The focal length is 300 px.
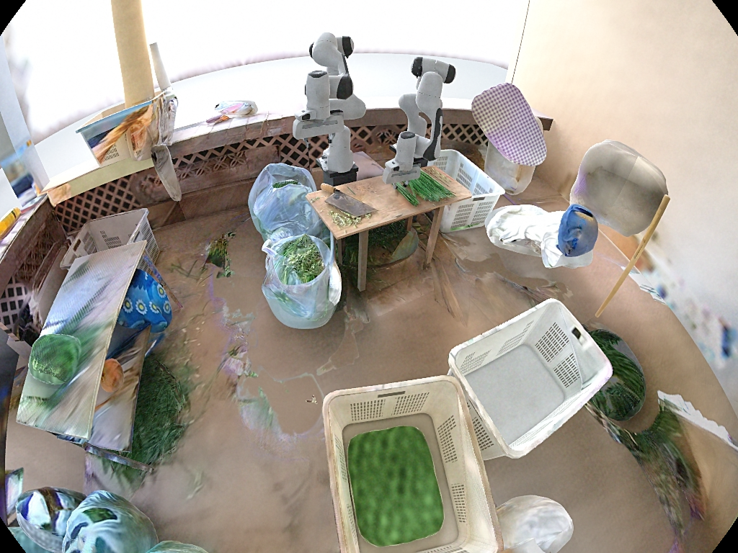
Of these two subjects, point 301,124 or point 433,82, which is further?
point 433,82

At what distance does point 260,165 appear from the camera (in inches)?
81.56

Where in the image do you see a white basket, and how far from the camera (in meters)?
[499, 370], 1.359 meters

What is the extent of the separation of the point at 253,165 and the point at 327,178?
82.3cm

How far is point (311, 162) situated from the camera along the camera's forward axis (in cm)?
216.1

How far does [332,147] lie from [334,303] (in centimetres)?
79.5

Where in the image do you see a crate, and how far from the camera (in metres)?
(114, 121), 1.238 metres

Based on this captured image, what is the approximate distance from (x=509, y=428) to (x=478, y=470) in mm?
489

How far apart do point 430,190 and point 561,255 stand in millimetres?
735

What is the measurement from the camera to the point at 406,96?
4.790 feet

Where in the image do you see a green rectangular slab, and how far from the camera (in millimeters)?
[382, 463], 995 millimeters

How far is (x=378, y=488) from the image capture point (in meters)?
0.927

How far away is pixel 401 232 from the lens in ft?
6.173

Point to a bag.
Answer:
(310, 302)

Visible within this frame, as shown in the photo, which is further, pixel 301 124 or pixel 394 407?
pixel 394 407

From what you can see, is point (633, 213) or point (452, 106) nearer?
point (633, 213)

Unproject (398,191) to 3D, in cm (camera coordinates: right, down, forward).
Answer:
(14.9, -42.4, 146.4)

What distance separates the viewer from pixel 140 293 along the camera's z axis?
1179 millimetres

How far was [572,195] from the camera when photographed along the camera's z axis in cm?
136.3

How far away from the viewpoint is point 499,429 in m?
1.153

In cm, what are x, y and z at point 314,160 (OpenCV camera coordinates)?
(-41.1, -87.9, 215.5)
